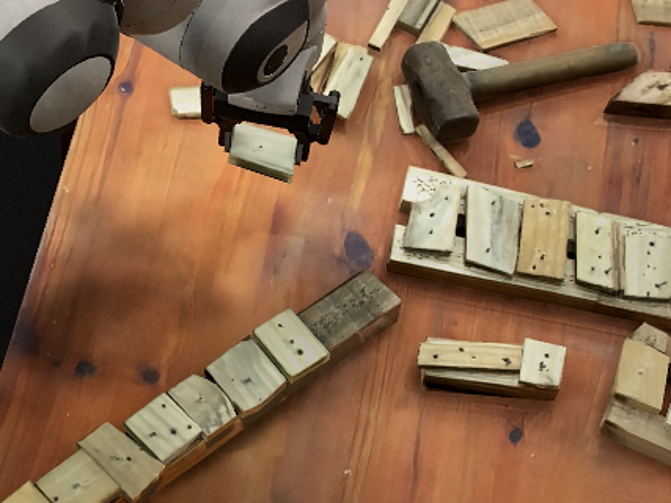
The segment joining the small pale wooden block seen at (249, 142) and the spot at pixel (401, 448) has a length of 1.1 ft.
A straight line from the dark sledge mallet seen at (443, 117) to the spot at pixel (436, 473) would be 1.3 ft long.
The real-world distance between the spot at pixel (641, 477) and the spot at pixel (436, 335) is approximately 0.8 ft.
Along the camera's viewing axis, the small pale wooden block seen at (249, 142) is 5.8 ft out.
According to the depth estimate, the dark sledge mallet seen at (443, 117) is 6.1 ft from the camera.
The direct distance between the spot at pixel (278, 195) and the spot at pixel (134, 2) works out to 2.1 ft.
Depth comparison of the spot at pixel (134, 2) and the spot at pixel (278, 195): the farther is the spot at pixel (278, 195).
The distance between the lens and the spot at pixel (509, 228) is 5.9 ft.
